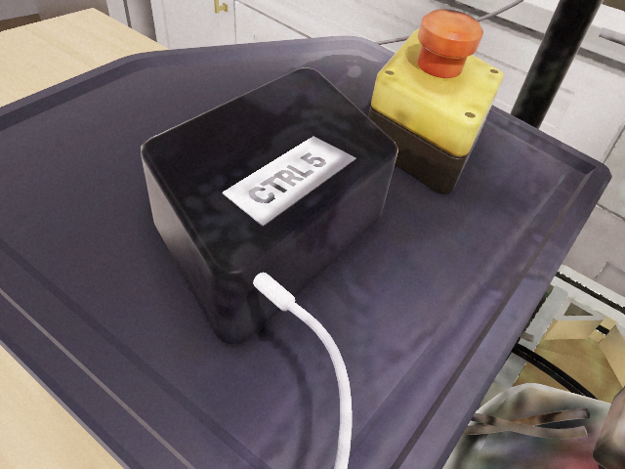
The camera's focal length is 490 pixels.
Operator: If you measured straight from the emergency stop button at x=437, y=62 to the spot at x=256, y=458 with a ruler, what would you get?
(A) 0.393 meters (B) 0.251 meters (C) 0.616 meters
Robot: B
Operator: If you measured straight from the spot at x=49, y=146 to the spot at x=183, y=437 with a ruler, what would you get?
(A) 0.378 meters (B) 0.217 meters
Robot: B
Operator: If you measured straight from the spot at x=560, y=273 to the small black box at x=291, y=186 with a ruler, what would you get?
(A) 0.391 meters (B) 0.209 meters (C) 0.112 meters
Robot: A
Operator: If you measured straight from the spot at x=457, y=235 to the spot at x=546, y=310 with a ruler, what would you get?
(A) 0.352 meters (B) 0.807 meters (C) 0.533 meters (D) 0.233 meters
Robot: D
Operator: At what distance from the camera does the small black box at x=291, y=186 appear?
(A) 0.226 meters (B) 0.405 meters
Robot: A
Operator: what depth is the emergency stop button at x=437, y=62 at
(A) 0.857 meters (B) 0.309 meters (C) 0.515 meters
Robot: B
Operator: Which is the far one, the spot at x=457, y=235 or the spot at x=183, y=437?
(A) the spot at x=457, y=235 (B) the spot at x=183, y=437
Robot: A
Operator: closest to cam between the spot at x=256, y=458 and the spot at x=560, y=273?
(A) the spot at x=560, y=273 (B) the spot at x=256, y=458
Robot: B
